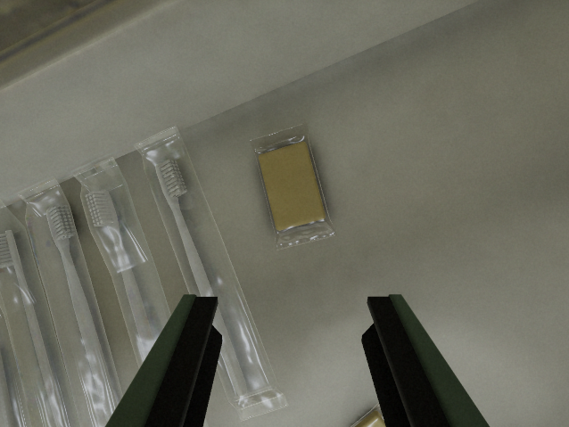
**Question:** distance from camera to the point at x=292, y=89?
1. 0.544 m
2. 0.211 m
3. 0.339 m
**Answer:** 2. 0.211 m

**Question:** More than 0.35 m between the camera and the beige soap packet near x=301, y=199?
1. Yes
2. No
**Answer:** 2. No

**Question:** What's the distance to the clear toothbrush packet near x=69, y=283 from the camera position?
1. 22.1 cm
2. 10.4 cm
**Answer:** 1. 22.1 cm

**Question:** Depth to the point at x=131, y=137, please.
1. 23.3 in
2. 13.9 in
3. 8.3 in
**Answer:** 3. 8.3 in

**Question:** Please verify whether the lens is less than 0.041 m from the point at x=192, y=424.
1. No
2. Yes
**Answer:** 1. No

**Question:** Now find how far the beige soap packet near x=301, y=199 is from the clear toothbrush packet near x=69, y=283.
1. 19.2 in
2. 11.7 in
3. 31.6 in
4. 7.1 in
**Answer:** 4. 7.1 in

